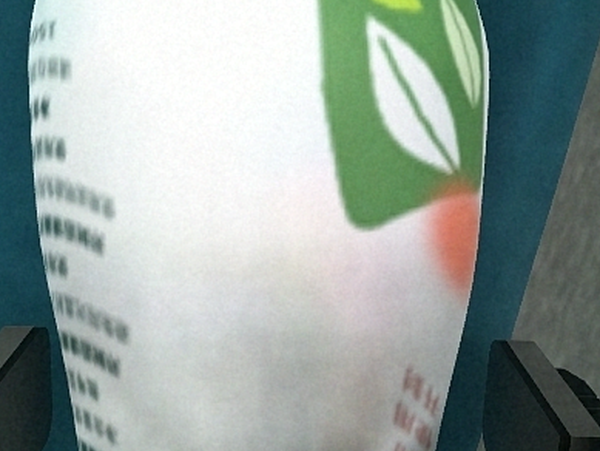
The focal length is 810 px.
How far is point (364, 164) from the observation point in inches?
3.75

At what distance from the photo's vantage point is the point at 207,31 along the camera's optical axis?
0.296ft

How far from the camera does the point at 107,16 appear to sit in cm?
9.4

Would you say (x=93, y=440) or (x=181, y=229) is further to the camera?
(x=93, y=440)

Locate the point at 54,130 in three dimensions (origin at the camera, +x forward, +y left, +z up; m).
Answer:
(0.103, 0.031, 0.012)

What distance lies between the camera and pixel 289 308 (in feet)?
0.319

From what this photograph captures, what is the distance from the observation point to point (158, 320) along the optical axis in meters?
0.099

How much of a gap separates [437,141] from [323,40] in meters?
0.020

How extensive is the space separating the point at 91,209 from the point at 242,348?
2.5 cm

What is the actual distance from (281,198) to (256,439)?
3.2cm

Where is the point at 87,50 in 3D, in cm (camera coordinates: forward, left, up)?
(9.6, 2.5, 2.1)

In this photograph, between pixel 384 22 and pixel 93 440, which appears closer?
pixel 384 22

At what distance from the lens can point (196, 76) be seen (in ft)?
0.298

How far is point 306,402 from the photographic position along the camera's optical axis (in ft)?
0.335

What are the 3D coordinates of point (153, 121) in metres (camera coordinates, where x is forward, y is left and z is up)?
(0.093, 0.017, 0.012)

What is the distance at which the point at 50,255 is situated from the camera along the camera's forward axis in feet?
0.364

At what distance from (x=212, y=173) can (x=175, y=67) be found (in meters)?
0.013

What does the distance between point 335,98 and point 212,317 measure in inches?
1.17

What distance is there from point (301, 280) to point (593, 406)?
2.41 inches

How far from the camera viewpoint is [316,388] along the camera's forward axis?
10.2 centimetres
